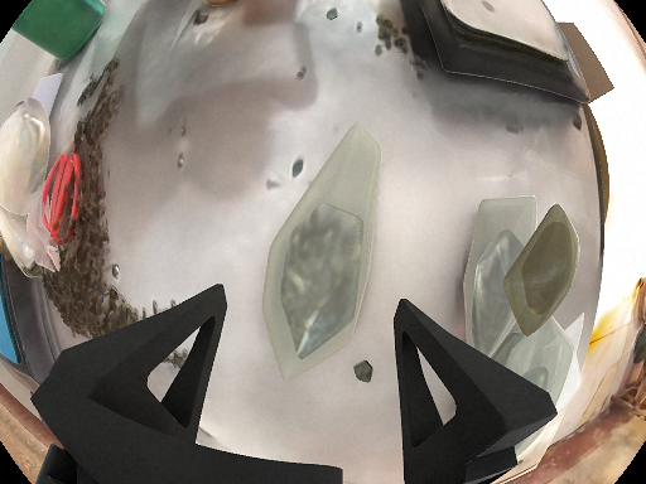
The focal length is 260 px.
Operator: How should the TCP move, along its own three axes, to reach the red scissors @ x=59, y=188 in centimetres? Digits only. Use signs: + is right and up and forward.
Robot: [-25.0, +4.7, +6.9]
Operator: offset fingertips→the spot at pixel x=168, y=182, gripper frame, all three axes
Use centimetres. Digits only. Count right and up and forward as positive.
Robot: [-11.6, +3.3, +8.6]
Operator: For the fingertips to meet the spot at pixel x=33, y=193, what sideways, vertical and forward/back shift is required in centimetres? Digits only. Count right and up and forward as positive.
Robot: [-30.3, +5.0, +6.1]
Operator: how far ahead along the gripper direction is the pale green bag @ x=333, y=270
Use centimetres. Digits only.
Robot: 3.4
Operator: Looking through the gripper camera, what's the vertical distance between the gripper's aim line and the spot at pixel x=375, y=402 in centimetres? Digits only. Use signs: + is up.
Robot: -12.1
